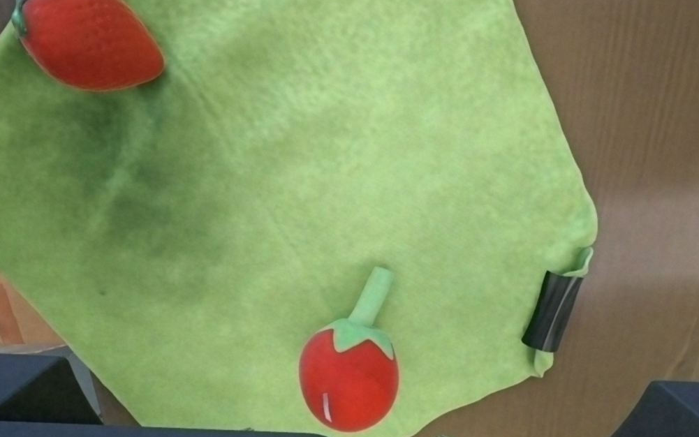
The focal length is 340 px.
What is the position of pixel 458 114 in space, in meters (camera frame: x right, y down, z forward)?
(0.052, -0.050, 0.163)

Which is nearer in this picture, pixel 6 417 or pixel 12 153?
pixel 6 417

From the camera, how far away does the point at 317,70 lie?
0.515ft

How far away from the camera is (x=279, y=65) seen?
15.7cm

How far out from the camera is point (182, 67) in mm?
150

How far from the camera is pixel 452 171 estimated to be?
17.0cm

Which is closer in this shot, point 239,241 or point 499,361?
point 239,241

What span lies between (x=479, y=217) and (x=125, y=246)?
187 mm

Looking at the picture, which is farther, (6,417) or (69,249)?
(69,249)

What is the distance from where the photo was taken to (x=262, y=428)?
213 mm

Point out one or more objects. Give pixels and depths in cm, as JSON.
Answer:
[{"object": "red toy tomato", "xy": [363, 394], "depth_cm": 14.8}, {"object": "red strawberry", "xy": [109, 54], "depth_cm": 12.7}]

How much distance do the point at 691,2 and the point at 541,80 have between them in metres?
0.072

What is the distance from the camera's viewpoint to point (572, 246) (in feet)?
0.591

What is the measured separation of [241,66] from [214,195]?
0.063 m

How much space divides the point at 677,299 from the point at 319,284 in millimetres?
204

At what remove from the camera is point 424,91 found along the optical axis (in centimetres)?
16.0

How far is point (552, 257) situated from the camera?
0.600ft

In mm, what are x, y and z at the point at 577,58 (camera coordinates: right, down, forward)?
(107, -75, 159)
